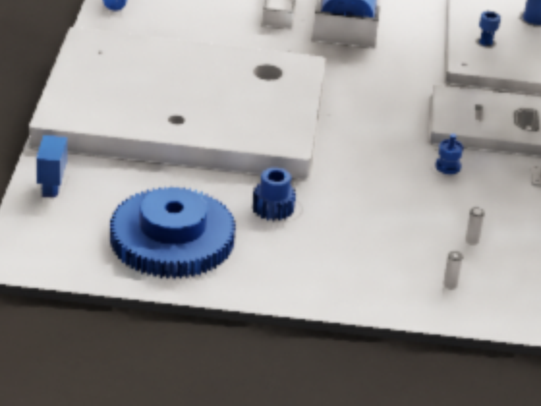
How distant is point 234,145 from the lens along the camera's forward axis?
84.6cm

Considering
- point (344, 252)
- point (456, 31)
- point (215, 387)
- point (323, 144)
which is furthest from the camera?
point (456, 31)

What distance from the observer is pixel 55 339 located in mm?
747

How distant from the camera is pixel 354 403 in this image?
726mm

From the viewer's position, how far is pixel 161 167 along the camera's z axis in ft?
2.788

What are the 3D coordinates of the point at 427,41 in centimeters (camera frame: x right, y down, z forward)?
(9.7, -10.0, 97.4)

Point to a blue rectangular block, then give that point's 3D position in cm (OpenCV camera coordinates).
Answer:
(45, 169), at (-11.3, -1.7, 80.8)

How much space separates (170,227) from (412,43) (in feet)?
0.856

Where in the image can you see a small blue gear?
(269,194)

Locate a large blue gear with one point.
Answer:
(151, 238)

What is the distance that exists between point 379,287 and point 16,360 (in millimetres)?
179

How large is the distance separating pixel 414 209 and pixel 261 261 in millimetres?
95

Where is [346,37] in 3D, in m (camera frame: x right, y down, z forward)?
(0.046, -0.100, 0.960)

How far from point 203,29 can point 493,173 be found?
0.210m

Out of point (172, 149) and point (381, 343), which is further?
point (172, 149)

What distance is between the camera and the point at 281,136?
2.810 feet

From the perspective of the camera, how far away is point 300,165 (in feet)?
2.768

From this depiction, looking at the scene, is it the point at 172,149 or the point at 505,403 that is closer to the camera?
the point at 505,403

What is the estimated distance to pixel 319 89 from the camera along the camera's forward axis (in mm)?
896

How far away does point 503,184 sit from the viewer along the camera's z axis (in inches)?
33.81
